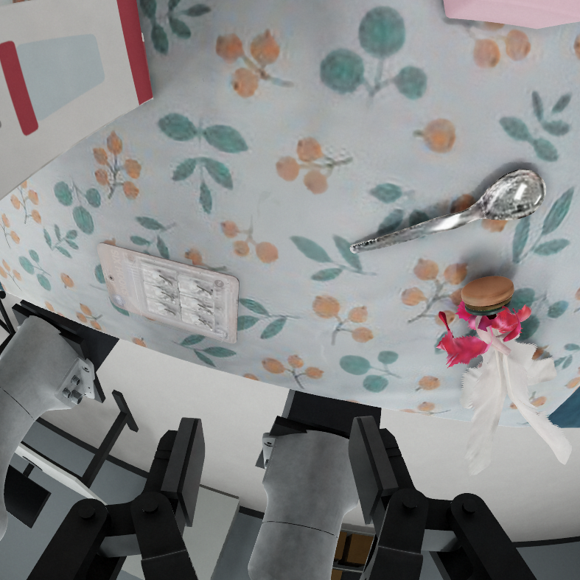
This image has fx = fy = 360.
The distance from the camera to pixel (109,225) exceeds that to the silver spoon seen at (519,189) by 12 cm.
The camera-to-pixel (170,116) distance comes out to 25 cm.
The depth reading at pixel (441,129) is 22 cm.
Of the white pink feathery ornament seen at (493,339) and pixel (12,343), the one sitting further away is pixel (12,343).
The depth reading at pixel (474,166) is 23 cm.
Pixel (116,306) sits 43 cm from the camera.
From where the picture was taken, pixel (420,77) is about 20 cm away.
